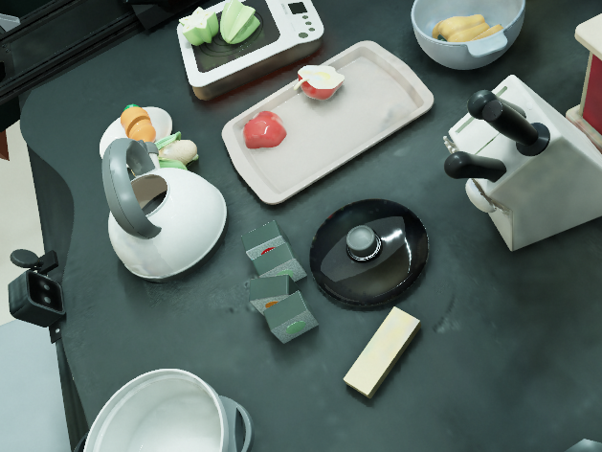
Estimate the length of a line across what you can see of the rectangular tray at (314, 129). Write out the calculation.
Real size ≈ 22.6 cm
Edge pixels: (238, 172), (408, 66)
Size in the image = √((408 - 238)² + (172 - 66)²) = 200 px
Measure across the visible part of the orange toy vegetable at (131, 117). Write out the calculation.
Real size ≈ 3.5 cm
Edge pixels: (121, 126), (144, 109)
Size in the image = √((144 - 121)² + (126 - 109)²) = 29 px
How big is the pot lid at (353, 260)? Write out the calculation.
Real size ≈ 11.2 cm
Edge pixels: (315, 280), (423, 225)
Size in the image = √((423 - 315)² + (280 - 225)²) = 121 px
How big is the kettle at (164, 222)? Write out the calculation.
Real size ≈ 12.8 cm
Edge pixels: (103, 179), (212, 257)
Size in the image = √((212 - 103)² + (257 - 179)²) = 134 px
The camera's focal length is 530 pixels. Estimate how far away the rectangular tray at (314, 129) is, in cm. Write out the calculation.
Distance from the camera = focal length · real size / size in the image = 530 · 22.6 / 200 = 59.9 cm
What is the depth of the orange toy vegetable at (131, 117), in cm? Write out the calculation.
Distance from the camera = focal length · real size / size in the image = 530 · 3.5 / 29 = 64.0 cm
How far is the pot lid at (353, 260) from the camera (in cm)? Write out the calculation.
Distance from the camera = focal length · real size / size in the image = 530 · 11.2 / 121 = 49.1 cm
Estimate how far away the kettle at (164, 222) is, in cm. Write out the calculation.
Distance from the camera = focal length · real size / size in the image = 530 · 12.8 / 134 = 50.6 cm
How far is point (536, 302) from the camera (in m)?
0.438
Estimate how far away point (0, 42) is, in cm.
91.1
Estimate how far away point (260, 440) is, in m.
0.437
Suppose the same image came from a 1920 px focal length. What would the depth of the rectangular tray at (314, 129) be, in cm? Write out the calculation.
Distance from the camera = focal length · real size / size in the image = 1920 · 22.6 / 200 = 217.0 cm
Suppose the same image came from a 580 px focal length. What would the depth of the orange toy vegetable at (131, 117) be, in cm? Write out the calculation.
Distance from the camera = focal length · real size / size in the image = 580 · 3.5 / 29 = 70.0 cm
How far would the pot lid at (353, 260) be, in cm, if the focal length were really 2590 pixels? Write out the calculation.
Distance from the camera = focal length · real size / size in the image = 2590 · 11.2 / 121 = 239.7 cm
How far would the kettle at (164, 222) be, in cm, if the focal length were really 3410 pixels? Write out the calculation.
Distance from the camera = focal length · real size / size in the image = 3410 · 12.8 / 134 = 325.7 cm
